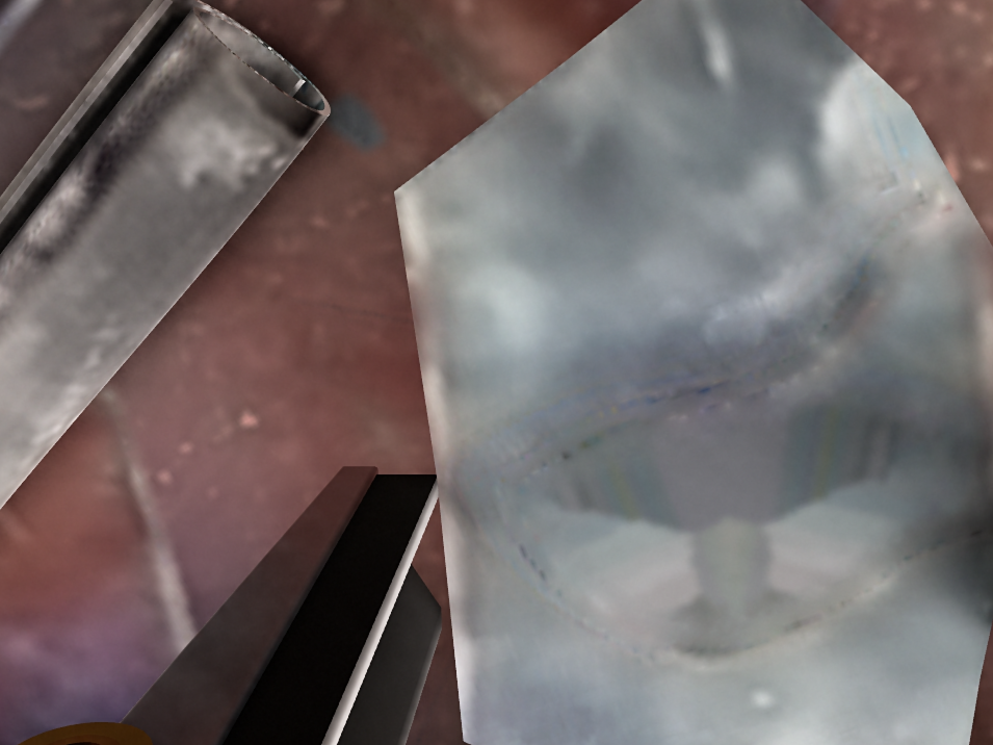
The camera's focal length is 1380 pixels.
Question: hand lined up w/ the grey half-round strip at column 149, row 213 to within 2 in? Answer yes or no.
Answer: no

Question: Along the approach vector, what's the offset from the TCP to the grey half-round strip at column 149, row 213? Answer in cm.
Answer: 1.2 cm

